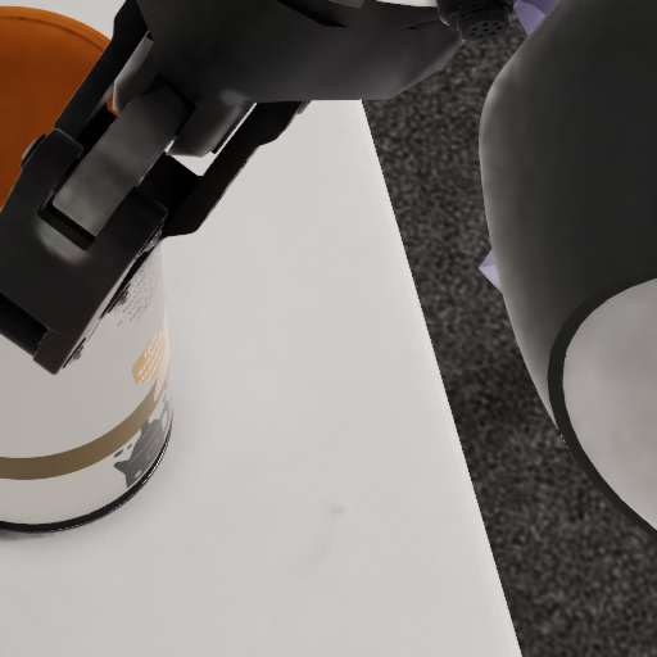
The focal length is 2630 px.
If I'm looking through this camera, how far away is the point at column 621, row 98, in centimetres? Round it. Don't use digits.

Twenty-nine centimetres

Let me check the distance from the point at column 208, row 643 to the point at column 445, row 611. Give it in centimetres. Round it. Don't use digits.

Six centimetres

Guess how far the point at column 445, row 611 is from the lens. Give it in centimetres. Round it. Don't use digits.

Sixty-nine centimetres

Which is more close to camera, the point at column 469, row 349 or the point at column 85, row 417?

The point at column 85, row 417

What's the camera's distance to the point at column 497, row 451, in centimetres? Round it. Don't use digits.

One hundred seventy-four centimetres

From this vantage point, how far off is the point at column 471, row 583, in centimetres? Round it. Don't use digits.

Sixty-nine centimetres

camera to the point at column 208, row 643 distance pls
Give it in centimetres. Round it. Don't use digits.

Sixty-nine centimetres

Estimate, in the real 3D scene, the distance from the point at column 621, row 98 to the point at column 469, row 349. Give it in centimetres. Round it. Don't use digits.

One hundred forty-nine centimetres

